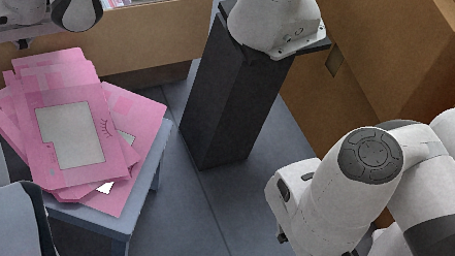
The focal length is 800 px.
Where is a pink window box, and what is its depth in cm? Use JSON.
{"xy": [90, 149], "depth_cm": 163.5}
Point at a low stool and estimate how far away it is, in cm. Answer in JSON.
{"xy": [76, 211], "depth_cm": 157.9}
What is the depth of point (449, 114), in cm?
120.8
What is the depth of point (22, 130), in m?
1.624
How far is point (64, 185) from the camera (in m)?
1.569
